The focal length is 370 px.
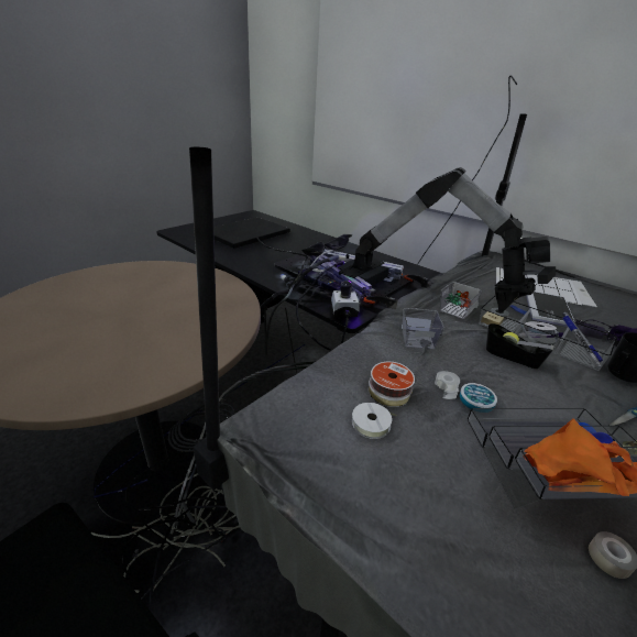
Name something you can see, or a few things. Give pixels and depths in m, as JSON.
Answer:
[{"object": "clear stationery holder", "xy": [416, 330], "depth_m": 0.993}, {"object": "orange cloth", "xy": [589, 457], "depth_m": 0.581}, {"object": "black tape dispenser", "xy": [512, 352], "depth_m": 0.996}]

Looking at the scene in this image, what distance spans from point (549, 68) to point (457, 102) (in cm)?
35.1

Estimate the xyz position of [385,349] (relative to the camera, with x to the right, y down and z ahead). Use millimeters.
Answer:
(184, 83, 1030)

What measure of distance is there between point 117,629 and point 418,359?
83.4 cm

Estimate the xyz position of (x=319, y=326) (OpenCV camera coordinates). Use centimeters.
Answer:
(0.5, 4.8, 244.5)

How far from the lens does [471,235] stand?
69.91 inches

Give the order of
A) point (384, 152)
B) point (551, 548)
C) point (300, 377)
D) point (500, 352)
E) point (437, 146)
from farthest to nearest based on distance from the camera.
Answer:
1. point (384, 152)
2. point (437, 146)
3. point (500, 352)
4. point (300, 377)
5. point (551, 548)

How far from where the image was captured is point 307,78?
2077 mm

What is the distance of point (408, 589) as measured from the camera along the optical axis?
53.8 cm

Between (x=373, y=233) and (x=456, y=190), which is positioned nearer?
(x=456, y=190)

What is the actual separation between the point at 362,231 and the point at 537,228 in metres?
0.920

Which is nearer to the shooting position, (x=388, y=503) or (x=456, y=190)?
(x=388, y=503)

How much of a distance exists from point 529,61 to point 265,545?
1.808m

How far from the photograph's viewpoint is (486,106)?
1536mm

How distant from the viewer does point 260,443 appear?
734 mm

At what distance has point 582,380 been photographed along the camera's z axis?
3.143 ft

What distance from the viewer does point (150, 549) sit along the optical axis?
123.7 cm

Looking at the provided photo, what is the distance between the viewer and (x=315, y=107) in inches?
83.07
